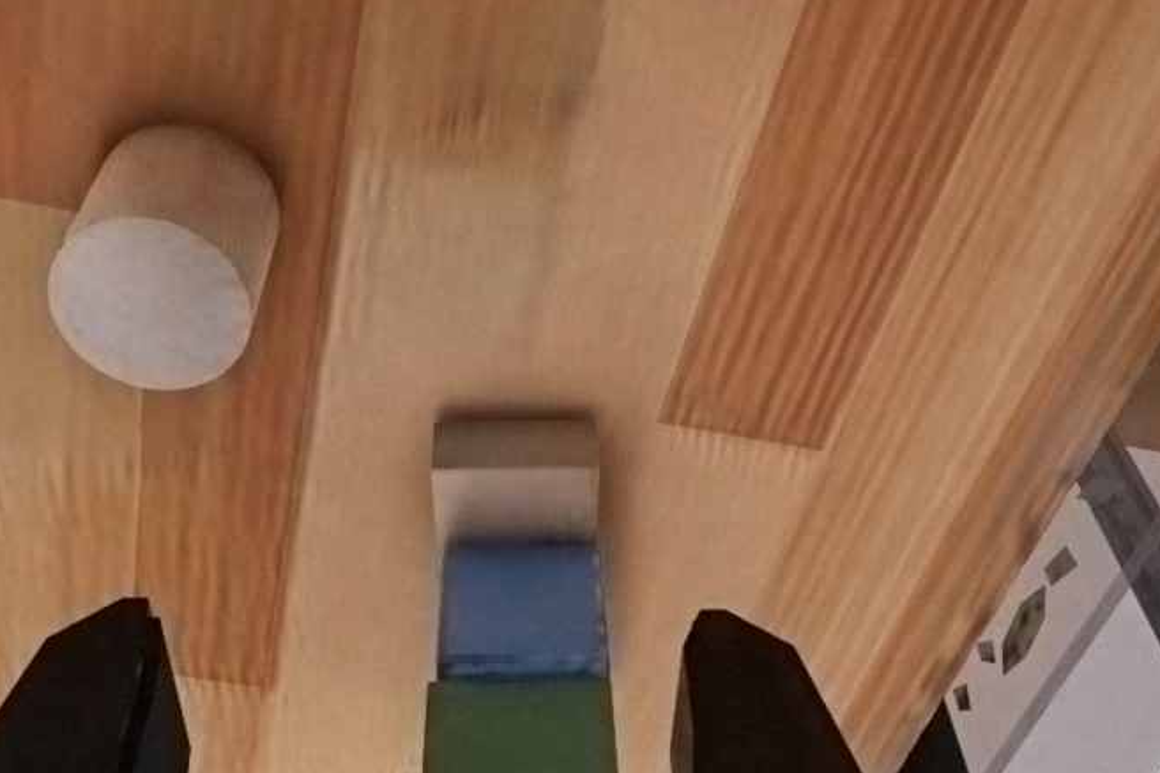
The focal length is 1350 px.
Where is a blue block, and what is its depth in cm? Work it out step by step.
Pixel: (488, 614)
Opposite edges: (438, 613), (606, 613)
Span in pixels = 606 - 438 = 168 px
Actual span ≈ 2.8 cm
Depth = focal length * actual span / span in pixels = 1350 * 2.8 / 168 = 22.5 cm
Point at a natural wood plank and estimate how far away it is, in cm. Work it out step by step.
Pixel: (494, 501)
Opposite edges: (433, 508), (597, 502)
Span in pixels = sqrt((597 - 433)^2 + (508 - 502)^2) = 164 px
Actual span ≈ 2.8 cm
Depth = focal length * actual span / span in pixels = 1350 * 2.8 / 164 = 23.0 cm
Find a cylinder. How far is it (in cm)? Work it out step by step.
Pixel: (167, 278)
Opposite edges: (112, 376), (230, 139)
Span in pixels = sqrt((230 - 112)^2 + (376 - 139)^2) = 265 px
Actual span ≈ 4.0 cm
Depth = focal length * actual span / span in pixels = 1350 * 4.0 / 265 = 20.4 cm
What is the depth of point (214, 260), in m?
0.19
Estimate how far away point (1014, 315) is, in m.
0.23
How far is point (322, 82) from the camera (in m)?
0.20
